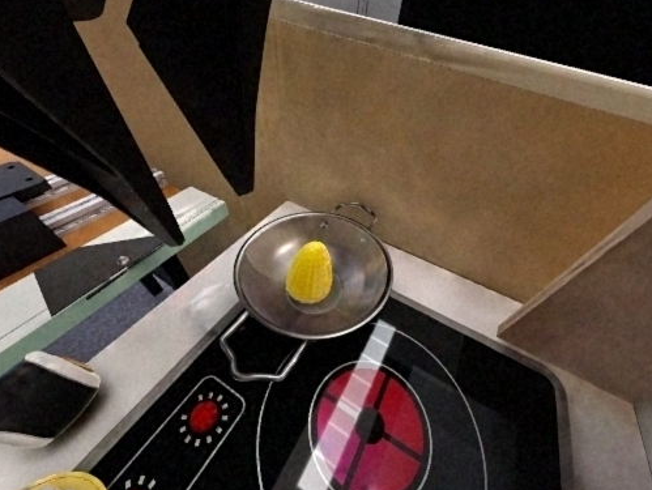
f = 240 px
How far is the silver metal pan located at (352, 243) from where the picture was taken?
18.4 centimeters.
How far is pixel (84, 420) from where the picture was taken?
11.9 centimeters.
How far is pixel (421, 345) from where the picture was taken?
14.8 centimeters.
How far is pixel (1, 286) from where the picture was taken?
22.6 centimeters.
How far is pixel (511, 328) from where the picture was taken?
14.8 centimeters.
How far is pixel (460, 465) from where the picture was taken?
11.1 centimeters.
